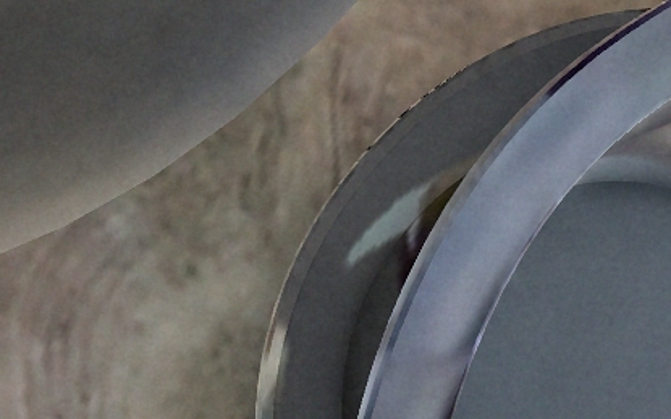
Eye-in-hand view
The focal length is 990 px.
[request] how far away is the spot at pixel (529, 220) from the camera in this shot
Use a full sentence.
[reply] In this image, the depth of the spot at pixel (529, 220) is roughly 170 millimeters.
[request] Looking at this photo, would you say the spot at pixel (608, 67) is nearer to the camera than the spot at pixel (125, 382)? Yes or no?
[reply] yes
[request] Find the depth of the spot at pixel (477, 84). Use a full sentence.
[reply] The estimated depth of the spot at pixel (477, 84) from the camera is 270 millimeters.
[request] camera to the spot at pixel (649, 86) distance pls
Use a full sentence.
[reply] The depth at the spot at pixel (649, 86) is 174 millimeters.
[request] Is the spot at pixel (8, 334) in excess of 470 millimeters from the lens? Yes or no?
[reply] no
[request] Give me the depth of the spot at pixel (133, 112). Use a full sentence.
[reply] In camera coordinates, the spot at pixel (133, 112) has a depth of 119 millimeters.
